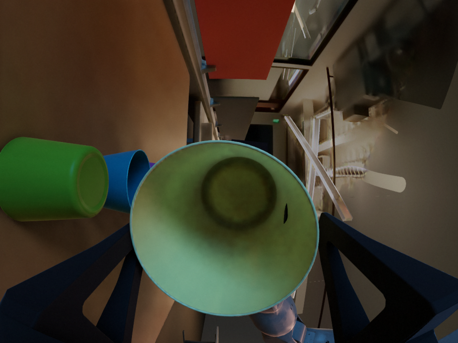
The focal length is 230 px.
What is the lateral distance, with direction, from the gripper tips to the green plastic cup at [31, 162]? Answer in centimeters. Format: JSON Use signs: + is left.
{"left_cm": 14}
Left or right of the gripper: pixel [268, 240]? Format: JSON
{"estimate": "right"}
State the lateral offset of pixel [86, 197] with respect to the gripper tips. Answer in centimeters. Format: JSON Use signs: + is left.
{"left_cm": 10}
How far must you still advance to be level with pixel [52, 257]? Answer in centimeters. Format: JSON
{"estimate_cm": 3}
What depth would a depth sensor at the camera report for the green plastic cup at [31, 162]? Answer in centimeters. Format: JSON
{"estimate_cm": 13}
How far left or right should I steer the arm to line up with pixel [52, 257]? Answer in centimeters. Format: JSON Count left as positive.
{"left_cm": 19}
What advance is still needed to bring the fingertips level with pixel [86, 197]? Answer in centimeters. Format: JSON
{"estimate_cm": 3}
